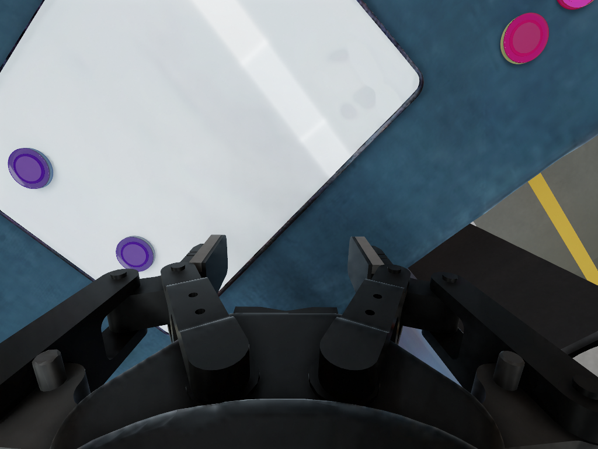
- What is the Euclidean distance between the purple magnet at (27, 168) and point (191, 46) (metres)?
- approx 0.154 metres
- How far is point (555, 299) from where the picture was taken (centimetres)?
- It's roughly 32.7 centimetres from the lens.
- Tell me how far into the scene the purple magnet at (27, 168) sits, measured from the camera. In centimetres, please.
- That's 22.1 centimetres.
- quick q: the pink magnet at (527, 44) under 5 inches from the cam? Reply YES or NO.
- NO
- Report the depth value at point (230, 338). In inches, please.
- It's roughly 2.4 inches from the lens.
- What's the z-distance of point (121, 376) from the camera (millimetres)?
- It's about 63 millimetres away.
